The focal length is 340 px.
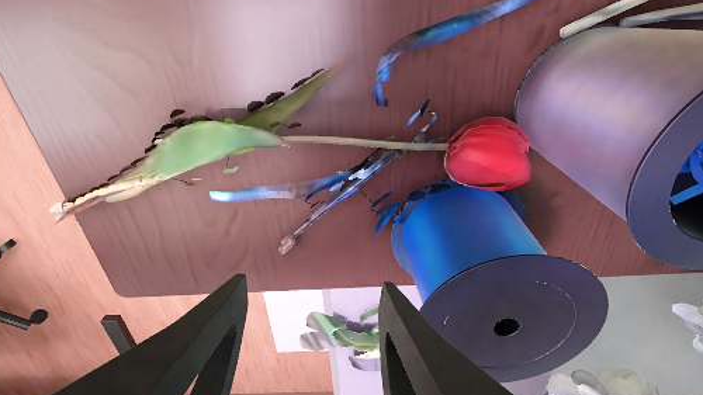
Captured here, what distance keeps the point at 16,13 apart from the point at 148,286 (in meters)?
0.203

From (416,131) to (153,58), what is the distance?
163 mm

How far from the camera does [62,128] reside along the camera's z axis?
209 mm

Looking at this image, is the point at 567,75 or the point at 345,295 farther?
the point at 345,295

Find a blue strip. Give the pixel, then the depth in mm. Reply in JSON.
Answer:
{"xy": [270, 193], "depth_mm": 237}

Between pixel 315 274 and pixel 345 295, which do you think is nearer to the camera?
pixel 315 274

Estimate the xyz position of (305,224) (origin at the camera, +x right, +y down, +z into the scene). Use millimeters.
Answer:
(-34, 20, 247)

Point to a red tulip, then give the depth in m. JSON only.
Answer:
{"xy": [477, 160], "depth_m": 0.198}

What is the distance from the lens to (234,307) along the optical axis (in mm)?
91

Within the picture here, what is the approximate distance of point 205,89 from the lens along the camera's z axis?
203 millimetres

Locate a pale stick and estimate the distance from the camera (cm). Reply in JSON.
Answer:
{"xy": [685, 11], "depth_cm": 19.4}

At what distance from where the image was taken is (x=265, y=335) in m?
1.430

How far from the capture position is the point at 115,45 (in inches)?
7.42

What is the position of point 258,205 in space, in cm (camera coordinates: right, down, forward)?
(-6.9, 0.6, 24.3)

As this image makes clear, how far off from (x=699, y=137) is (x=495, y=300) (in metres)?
0.098

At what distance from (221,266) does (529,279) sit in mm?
214

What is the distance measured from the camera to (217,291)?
88 millimetres

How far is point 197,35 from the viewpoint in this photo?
0.620ft

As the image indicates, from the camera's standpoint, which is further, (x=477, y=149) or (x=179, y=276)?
(x=179, y=276)

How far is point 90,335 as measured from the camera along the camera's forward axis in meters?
1.394
